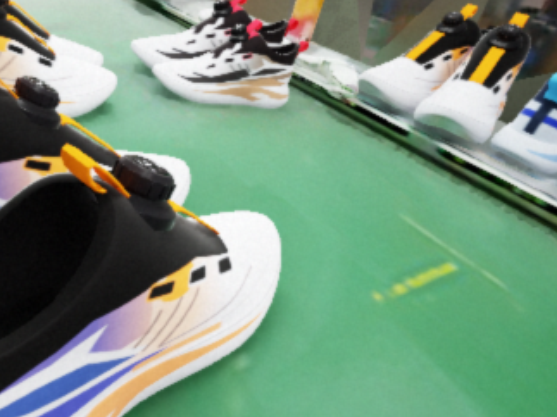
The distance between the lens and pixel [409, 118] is 0.675 m.
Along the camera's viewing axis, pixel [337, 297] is 0.339 m out.
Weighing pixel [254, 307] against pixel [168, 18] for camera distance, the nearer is pixel [254, 307].
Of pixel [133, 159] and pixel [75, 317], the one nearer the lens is pixel [75, 317].
